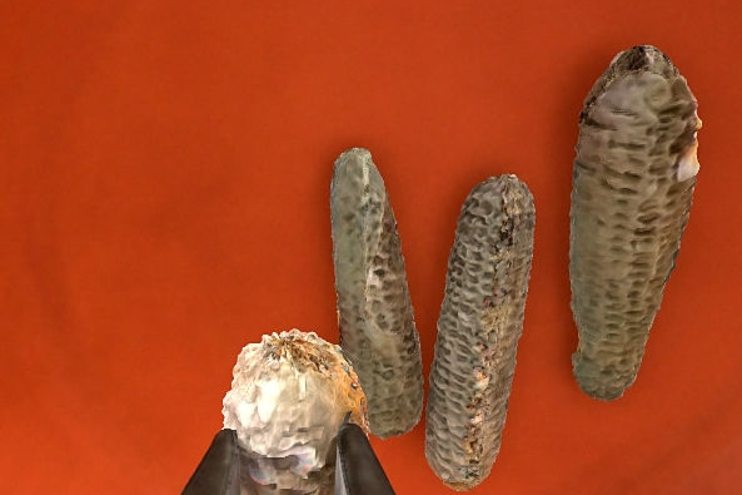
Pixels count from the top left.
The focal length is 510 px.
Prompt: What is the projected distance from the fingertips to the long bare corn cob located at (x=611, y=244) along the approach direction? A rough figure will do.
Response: 3 inches

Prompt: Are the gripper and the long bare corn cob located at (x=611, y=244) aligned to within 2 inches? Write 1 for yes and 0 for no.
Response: 0

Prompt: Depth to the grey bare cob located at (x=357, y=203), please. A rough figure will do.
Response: 6 inches

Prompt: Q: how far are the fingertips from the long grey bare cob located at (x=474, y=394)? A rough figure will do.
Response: 4 inches

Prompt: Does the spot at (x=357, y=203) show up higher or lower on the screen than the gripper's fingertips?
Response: higher

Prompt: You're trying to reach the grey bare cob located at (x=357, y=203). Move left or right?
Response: right

